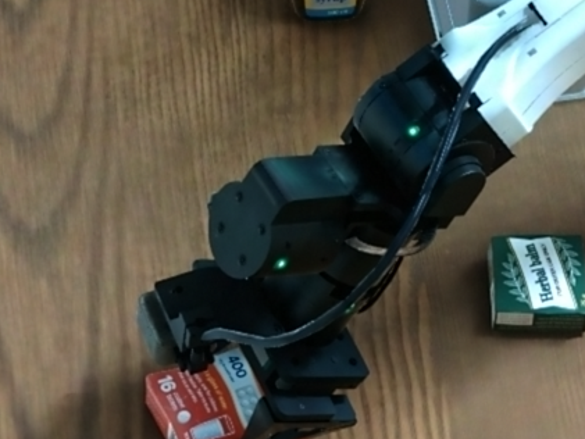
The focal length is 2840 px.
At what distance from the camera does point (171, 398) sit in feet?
5.933

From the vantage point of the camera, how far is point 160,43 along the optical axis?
2.023 meters

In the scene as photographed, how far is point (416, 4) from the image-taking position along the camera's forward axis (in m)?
2.049

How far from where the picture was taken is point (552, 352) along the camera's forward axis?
187.5cm

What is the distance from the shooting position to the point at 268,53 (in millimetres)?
2020

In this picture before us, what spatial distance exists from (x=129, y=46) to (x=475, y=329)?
33.7 cm

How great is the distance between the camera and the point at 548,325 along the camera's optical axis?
1874 millimetres

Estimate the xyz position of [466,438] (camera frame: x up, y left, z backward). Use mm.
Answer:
(-141, -112, -1835)

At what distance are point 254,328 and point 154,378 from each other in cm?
13.2

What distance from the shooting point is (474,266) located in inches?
75.39

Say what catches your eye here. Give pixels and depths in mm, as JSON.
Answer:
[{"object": "dark green small box", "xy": [550, 274], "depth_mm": 1878}]

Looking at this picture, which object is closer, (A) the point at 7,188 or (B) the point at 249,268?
(B) the point at 249,268

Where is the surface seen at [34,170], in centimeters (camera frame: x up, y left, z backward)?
(3.4, 17.8, -195.6)

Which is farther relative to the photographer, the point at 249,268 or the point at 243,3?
the point at 243,3

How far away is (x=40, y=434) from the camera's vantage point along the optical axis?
6.010 ft

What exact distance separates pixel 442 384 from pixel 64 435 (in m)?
0.248

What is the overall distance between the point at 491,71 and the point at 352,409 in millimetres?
251

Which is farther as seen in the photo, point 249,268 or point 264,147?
point 264,147
